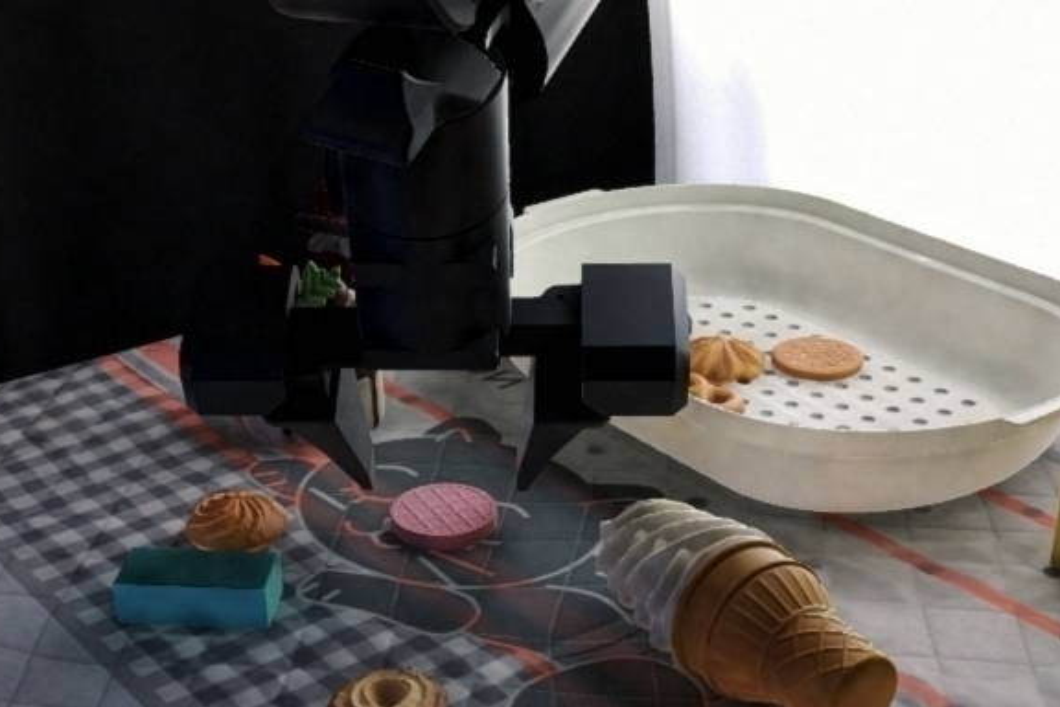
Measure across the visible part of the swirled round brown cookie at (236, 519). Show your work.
True size ≈ 4.0 cm
Endpoints: (189, 518), (286, 522)
Size in pixels = √((286 − 189)² + (522 − 518)²) = 97 px
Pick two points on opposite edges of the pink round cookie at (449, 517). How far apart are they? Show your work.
True size ≈ 4.4 cm
Endpoints: (390, 517), (496, 517)
Size in pixels = 496 − 390 = 106 px
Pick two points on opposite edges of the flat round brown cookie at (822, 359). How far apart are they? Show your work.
True size ≈ 4.3 cm
Endpoints: (771, 359), (863, 359)
Size in pixels = 863 − 771 = 92 px
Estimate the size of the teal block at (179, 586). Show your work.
True size ≈ 6.4 cm
Endpoints: (112, 583), (281, 591)
Size in pixels = √((281 − 112)² + (591 − 583)²) = 169 px
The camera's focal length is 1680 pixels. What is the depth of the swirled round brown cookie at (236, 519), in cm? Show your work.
Depth = focal length × true size ÷ size in pixels = 1680 × 4.0 ÷ 97 = 69.3 cm
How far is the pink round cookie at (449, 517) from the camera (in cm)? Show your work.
Depth = focal length × true size ÷ size in pixels = 1680 × 4.4 ÷ 106 = 69.7 cm
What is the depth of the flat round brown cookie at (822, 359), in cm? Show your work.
Depth = focal length × true size ÷ size in pixels = 1680 × 4.3 ÷ 92 = 78.5 cm
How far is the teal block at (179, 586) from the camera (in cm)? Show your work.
Depth = focal length × true size ÷ size in pixels = 1680 × 6.4 ÷ 169 = 63.6 cm
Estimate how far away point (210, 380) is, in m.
0.614
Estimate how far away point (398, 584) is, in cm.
66.3
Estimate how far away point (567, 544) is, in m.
0.685
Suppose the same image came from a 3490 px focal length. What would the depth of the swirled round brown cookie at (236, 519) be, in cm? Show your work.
Depth = focal length × true size ÷ size in pixels = 3490 × 4.0 ÷ 97 = 143.9 cm
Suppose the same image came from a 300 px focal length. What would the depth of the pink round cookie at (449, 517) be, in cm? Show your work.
Depth = focal length × true size ÷ size in pixels = 300 × 4.4 ÷ 106 = 12.5 cm
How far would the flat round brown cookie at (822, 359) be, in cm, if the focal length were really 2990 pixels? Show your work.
Depth = focal length × true size ÷ size in pixels = 2990 × 4.3 ÷ 92 = 139.8 cm
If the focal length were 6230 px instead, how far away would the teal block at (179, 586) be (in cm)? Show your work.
Depth = focal length × true size ÷ size in pixels = 6230 × 6.4 ÷ 169 = 235.9 cm
